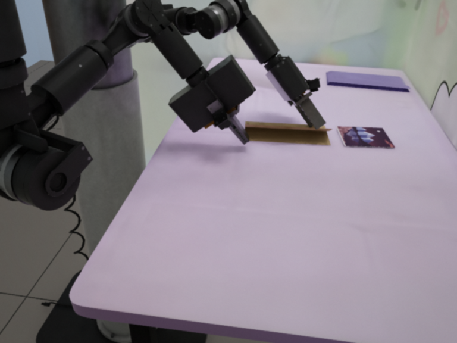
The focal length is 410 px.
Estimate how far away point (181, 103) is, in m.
0.76
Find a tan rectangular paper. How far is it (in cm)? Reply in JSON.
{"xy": [261, 133], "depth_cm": 87.9}
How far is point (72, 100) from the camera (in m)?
0.62
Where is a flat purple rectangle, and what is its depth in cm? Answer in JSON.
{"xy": [335, 80], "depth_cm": 114.7}
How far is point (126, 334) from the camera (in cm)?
124.5
